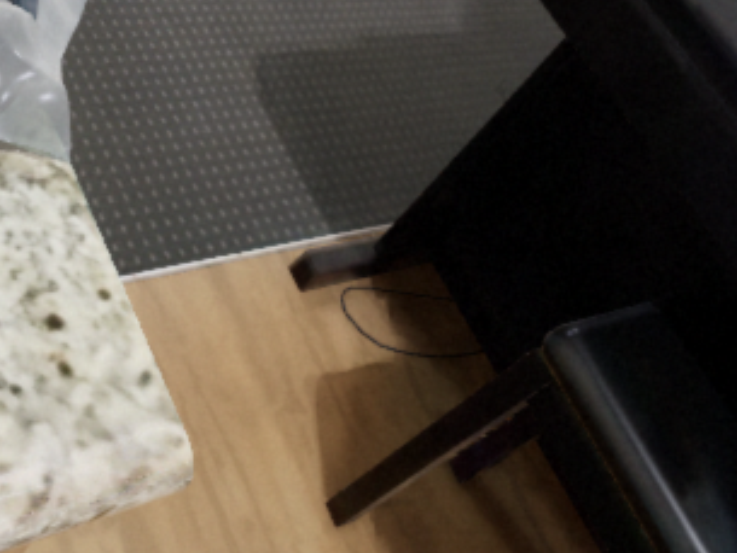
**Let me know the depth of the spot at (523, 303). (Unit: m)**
approx. 1.62 metres

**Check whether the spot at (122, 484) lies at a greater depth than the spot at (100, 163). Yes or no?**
no

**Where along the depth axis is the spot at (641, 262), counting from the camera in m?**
approx. 1.48 metres

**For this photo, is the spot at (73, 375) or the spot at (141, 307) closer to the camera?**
the spot at (73, 375)

